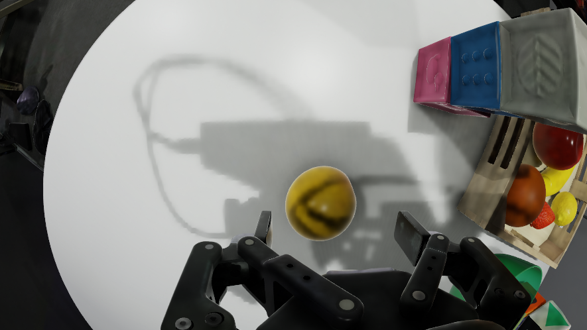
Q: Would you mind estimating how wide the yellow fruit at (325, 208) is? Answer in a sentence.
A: For the yellow fruit at (325, 208), the width is 0.055 meters.
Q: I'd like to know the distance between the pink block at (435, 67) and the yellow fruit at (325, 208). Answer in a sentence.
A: A straight line from the pink block at (435, 67) to the yellow fruit at (325, 208) would be 0.148 meters long.
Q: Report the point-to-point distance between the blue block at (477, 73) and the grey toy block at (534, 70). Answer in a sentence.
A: The distance of the blue block at (477, 73) from the grey toy block at (534, 70) is about 0.049 meters.
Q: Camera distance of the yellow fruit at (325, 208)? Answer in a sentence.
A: The yellow fruit at (325, 208) lies at roughly 0.169 meters from the camera.
